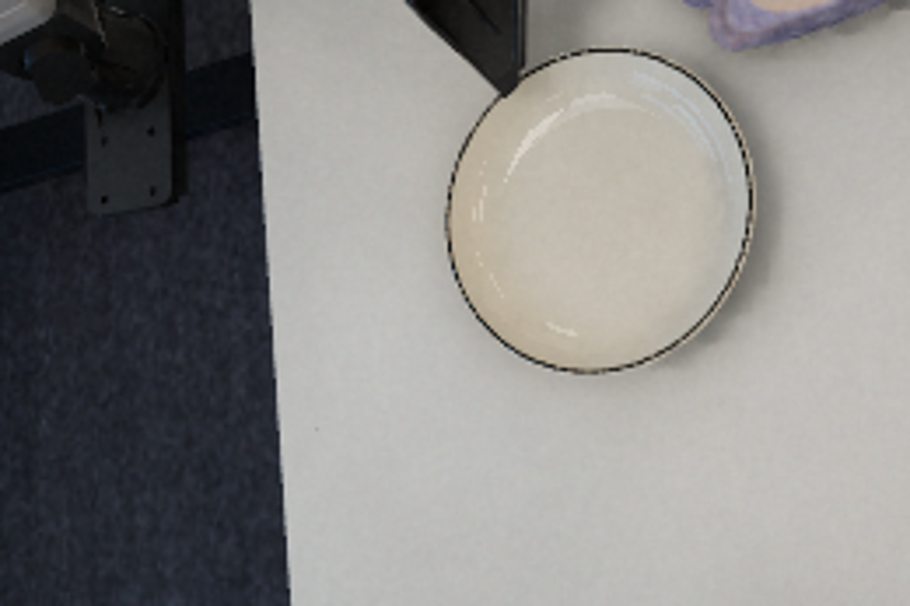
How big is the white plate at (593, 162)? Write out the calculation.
True span ≈ 18.5 cm
Edge pixels: (483, 328), (717, 94)
Span in pixels = √((717 - 483)² + (328 - 94)²) = 331 px
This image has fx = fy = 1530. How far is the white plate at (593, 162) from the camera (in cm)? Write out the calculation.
Distance = focal length · true span / span in pixels = 1530 · 18.5 / 331 = 85.5 cm
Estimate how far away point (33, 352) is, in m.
2.065
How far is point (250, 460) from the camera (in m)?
1.889
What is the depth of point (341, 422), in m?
0.942
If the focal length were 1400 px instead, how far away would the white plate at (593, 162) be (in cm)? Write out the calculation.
Distance = focal length · true span / span in pixels = 1400 · 18.5 / 331 = 78.2 cm
